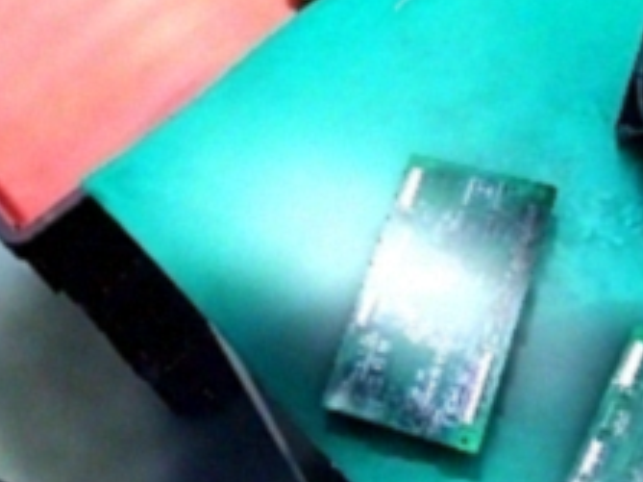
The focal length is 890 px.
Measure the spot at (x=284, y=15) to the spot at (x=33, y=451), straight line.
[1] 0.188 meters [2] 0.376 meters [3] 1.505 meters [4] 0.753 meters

4

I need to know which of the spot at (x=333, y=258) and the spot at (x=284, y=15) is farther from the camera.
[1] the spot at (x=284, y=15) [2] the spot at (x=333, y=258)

1

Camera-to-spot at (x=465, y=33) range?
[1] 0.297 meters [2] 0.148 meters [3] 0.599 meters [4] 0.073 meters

3

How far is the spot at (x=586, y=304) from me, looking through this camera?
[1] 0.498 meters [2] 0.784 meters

1

